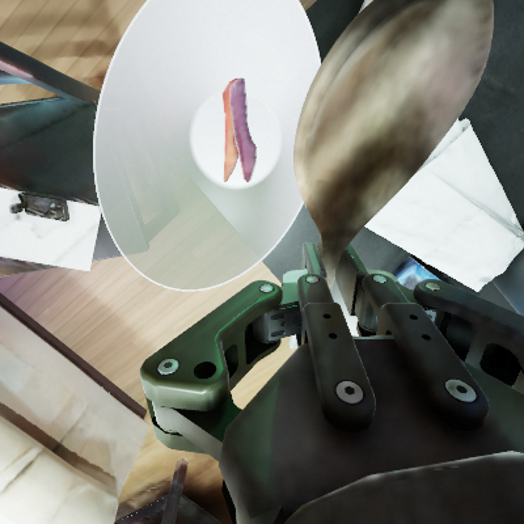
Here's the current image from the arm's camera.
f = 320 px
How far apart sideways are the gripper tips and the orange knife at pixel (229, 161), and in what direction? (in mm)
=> 93 to the left
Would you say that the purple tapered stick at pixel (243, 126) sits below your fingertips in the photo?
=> no
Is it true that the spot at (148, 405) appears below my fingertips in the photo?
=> yes
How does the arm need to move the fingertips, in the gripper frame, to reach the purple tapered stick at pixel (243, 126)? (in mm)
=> 67 to the left / 39 up / 380 forward
